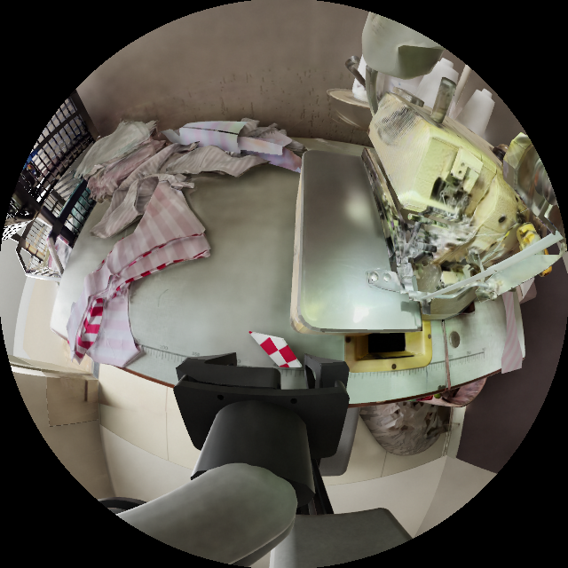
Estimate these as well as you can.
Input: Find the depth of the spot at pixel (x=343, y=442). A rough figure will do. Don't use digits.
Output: Fifty-nine centimetres.
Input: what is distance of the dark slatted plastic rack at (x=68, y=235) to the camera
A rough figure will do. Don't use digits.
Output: Twenty-seven centimetres.
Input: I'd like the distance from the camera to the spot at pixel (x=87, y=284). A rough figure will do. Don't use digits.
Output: Twenty-two centimetres.
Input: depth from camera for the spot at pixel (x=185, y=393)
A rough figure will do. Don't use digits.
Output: Nine centimetres.
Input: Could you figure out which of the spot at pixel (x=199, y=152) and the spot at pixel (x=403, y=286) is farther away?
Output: The spot at pixel (x=199, y=152).
